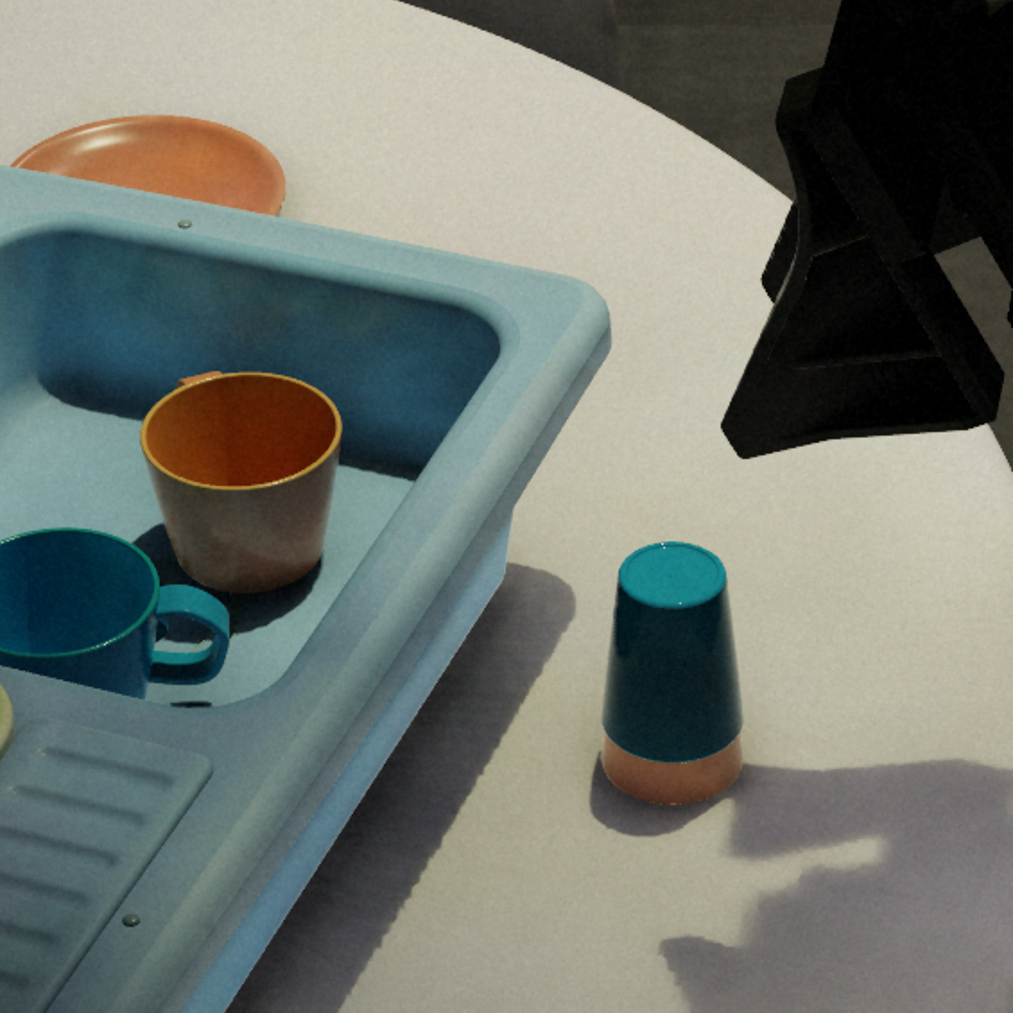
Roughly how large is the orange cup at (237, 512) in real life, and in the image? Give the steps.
Actual size ≈ 6.6 cm
Edges: (235, 591), (243, 372)
Size in the image = √((243 − 235)² + (591 − 372)²) = 219 px
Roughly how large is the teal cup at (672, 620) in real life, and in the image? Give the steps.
Actual size ≈ 6.3 cm
Edges: (672, 541), (672, 763)
Size in the image = 763 − 541 = 222 px
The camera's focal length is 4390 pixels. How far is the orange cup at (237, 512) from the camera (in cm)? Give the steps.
Depth = focal length × actual size ÷ size in the image = 4390 × 6.6 ÷ 219 = 132.3 cm
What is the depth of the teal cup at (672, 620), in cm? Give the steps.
Depth = focal length × actual size ÷ size in the image = 4390 × 6.3 ÷ 222 = 124.6 cm
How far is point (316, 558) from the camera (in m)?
1.28
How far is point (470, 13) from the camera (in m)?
2.17
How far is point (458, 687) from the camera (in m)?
1.30
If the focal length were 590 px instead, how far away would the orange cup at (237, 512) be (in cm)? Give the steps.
Depth = focal length × actual size ÷ size in the image = 590 × 6.6 ÷ 219 = 17.8 cm
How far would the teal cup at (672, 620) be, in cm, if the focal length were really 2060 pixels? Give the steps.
Depth = focal length × actual size ÷ size in the image = 2060 × 6.3 ÷ 222 = 58.5 cm
